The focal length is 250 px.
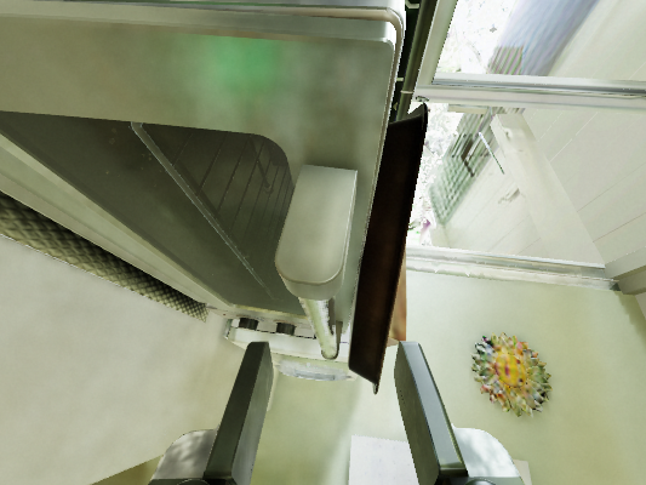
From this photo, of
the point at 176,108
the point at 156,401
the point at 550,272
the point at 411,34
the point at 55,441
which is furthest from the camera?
the point at 550,272

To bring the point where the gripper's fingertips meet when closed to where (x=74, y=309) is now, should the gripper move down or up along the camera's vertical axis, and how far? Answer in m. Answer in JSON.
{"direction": "down", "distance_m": 0.020}

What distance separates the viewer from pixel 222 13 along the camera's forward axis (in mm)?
64

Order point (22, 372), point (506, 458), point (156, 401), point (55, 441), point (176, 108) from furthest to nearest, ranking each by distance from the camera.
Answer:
point (156, 401) > point (55, 441) > point (22, 372) > point (176, 108) > point (506, 458)

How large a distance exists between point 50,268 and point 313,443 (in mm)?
1018

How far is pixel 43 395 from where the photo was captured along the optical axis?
0.745 ft

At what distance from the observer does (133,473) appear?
92.8cm

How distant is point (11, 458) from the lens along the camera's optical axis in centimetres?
21.1

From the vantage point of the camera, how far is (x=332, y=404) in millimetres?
979

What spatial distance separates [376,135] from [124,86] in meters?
0.077

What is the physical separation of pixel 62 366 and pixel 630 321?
177.2 cm

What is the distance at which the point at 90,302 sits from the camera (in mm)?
258

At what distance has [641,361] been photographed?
96.1cm

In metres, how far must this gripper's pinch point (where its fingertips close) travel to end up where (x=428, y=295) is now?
1.186

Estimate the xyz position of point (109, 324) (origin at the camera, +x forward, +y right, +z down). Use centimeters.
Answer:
(28.1, -22.4, 8.7)

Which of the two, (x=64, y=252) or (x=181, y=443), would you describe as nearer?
(x=181, y=443)

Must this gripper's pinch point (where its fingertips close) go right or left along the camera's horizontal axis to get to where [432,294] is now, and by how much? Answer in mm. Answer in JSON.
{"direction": "right", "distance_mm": 512}

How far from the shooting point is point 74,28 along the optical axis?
0.067 m

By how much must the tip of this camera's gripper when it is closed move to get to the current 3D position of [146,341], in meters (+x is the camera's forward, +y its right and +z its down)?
(0.236, -0.227, 0.084)

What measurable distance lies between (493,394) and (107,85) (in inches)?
50.67

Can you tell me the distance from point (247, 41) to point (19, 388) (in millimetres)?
311

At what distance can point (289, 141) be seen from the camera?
0.278 feet

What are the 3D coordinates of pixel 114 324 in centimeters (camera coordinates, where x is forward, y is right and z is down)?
(28.6, -22.4, 8.9)

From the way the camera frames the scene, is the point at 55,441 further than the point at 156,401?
No

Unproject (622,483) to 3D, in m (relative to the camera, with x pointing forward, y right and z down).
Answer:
(0.802, 1.006, 0.803)

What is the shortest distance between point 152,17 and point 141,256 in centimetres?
20.5
